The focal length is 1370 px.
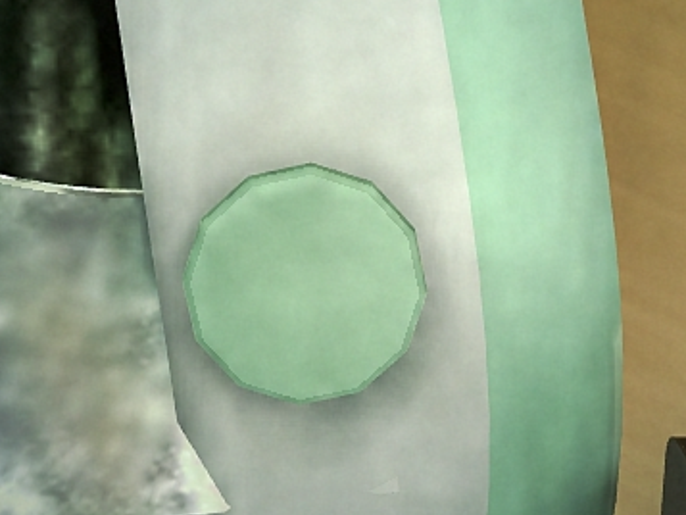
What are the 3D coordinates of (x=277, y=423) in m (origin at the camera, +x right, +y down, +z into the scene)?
(-0.007, 0.018, 0.152)

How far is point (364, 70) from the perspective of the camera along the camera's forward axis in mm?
142

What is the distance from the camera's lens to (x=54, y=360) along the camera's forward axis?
0.143m

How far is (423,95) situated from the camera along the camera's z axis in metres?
0.143

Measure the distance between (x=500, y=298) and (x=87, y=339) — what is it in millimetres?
45

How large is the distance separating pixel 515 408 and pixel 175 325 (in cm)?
3.9

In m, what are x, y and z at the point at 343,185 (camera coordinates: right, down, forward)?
(0.000, -0.007, 0.141)

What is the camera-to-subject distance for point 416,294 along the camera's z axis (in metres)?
0.143

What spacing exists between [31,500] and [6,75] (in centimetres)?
4.6

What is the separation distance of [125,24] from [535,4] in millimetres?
43

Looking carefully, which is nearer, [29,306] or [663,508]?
[29,306]

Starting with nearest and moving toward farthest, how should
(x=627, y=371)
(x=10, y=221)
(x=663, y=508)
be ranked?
(x=10, y=221), (x=663, y=508), (x=627, y=371)

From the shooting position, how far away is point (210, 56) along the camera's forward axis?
0.458ft

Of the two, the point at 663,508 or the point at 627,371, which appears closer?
the point at 663,508

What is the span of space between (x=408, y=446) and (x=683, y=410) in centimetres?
10.2

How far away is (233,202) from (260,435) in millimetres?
28

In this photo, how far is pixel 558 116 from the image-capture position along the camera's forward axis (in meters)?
0.148

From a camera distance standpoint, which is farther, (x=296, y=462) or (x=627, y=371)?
(x=627, y=371)

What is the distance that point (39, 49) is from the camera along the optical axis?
0.147m

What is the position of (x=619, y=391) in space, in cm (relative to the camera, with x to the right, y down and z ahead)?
(3.3, 1.6, 16.2)

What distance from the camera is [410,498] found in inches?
6.16

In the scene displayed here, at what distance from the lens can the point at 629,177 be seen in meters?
0.239

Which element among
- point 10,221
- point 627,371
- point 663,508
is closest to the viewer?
point 10,221
